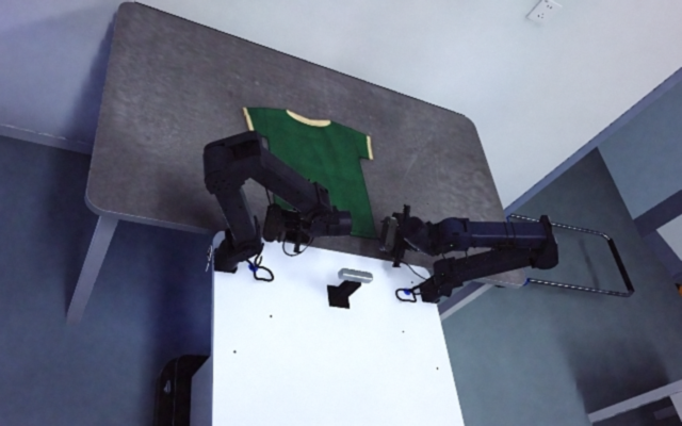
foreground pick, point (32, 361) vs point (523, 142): Point (32, 361).
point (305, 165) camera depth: 167 cm.
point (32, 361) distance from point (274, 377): 94 cm.
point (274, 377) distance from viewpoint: 125 cm.
